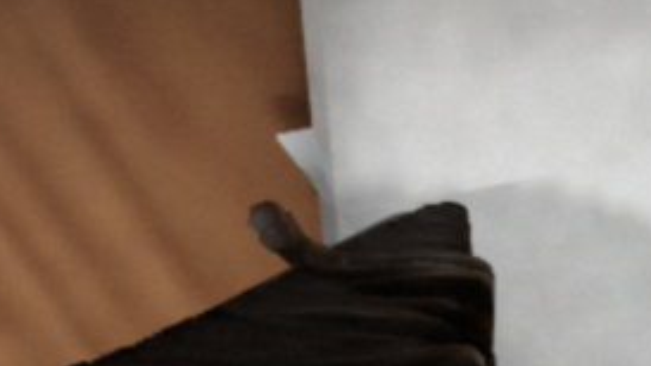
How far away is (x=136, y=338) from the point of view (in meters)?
0.125

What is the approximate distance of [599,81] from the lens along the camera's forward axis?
10.0 centimetres

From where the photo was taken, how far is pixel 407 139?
10.4 cm

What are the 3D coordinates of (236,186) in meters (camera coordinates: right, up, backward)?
(-0.006, 0.000, -0.114)

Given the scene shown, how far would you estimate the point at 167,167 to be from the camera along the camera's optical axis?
0.113m

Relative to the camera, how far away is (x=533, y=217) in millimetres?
108

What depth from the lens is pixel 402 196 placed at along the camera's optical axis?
107 millimetres

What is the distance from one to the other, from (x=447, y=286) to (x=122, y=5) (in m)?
0.063

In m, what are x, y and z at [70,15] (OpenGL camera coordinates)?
(-0.015, 0.010, -0.105)

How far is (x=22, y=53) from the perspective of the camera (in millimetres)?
107

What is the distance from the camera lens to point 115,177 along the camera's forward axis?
11.4cm

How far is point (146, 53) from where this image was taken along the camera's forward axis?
106mm

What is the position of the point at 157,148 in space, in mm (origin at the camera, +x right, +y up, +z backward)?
(-11, 2, -112)

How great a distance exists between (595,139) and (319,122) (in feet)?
0.056
